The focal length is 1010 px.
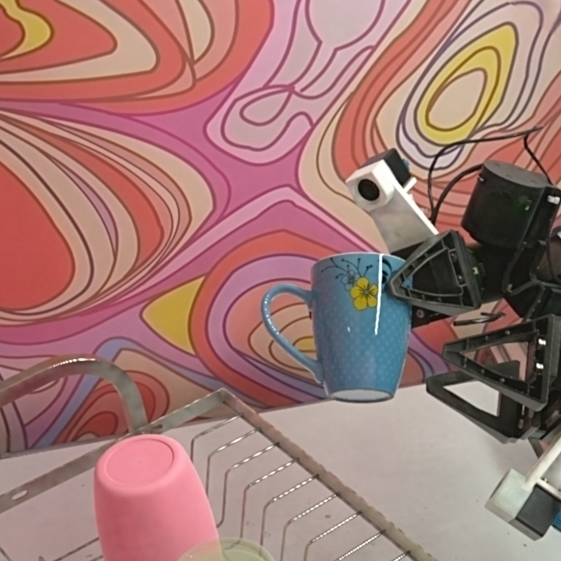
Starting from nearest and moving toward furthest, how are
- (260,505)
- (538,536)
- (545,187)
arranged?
(538,536) → (545,187) → (260,505)

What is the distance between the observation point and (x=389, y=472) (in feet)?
3.78

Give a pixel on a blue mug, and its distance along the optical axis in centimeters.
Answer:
(365, 349), 74.7 centimeters

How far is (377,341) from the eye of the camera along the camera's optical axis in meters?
0.75

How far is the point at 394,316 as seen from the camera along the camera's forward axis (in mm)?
758

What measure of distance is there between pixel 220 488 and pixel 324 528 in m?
0.14

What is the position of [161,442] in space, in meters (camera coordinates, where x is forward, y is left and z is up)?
(0.640, 0.076, -0.103)

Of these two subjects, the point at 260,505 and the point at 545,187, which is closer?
the point at 545,187

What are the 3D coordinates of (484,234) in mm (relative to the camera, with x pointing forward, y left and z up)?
(873, -175, 39)

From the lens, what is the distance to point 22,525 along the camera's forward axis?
1.15 meters

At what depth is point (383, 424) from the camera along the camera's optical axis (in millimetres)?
1228

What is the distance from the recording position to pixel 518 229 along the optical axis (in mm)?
871

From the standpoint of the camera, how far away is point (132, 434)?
0.74 meters

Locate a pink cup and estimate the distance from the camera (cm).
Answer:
(164, 497), 60.7 cm

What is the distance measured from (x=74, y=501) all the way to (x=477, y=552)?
0.47m

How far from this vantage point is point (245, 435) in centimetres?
73.3

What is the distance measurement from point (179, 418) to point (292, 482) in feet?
1.41

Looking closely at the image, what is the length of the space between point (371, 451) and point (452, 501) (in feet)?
0.42
